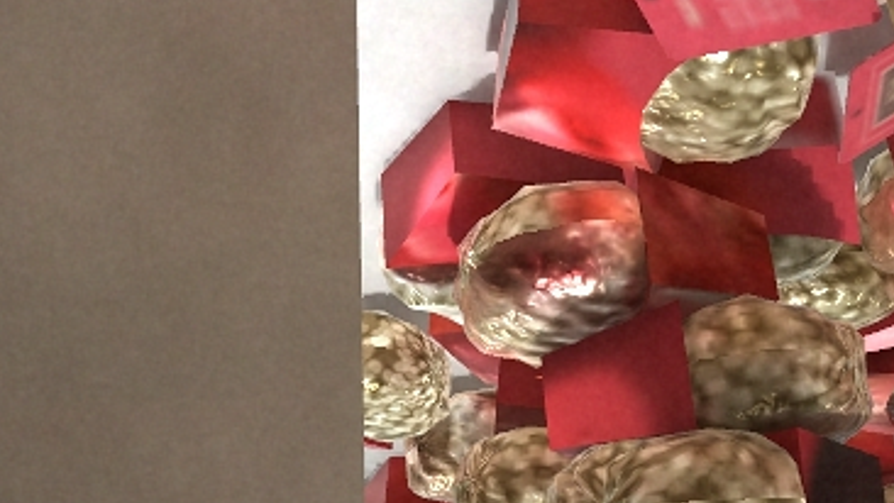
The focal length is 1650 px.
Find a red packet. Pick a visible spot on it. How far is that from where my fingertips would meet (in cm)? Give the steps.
Where the fingertips would meet: at (485, 114), depth ≈ 12.9 cm
Red packet: at (602, 269), depth ≈ 46.4 cm
Forward = object depth - fingertip depth = 46.4 - 12.9 = 33.5 cm
Right of the fingertips ≈ 3.4 cm
Down from the fingertips ≈ 6.0 cm
Total distance = √(forward² + right² + down²) = √(33.5² + 3.4² + 6.0²) = 34.2 cm
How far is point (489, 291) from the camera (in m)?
0.476
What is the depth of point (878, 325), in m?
0.595
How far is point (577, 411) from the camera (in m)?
0.480
